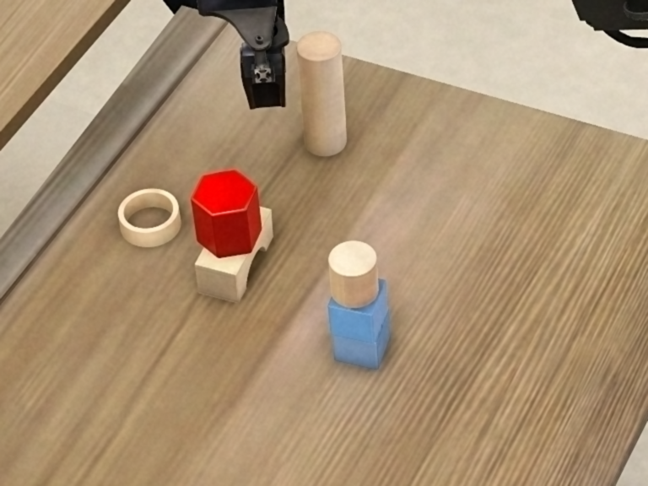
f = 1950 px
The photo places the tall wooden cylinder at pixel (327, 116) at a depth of 1.30 m.
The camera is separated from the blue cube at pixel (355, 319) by 1.17 m.
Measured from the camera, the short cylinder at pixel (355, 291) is 1.15 m away.
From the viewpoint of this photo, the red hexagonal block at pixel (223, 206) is 1.21 m away.
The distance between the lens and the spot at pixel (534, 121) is 1.35 m.
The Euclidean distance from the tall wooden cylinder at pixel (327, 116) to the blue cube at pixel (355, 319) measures 0.19 m.
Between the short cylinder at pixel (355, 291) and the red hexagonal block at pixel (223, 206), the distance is 0.11 m.
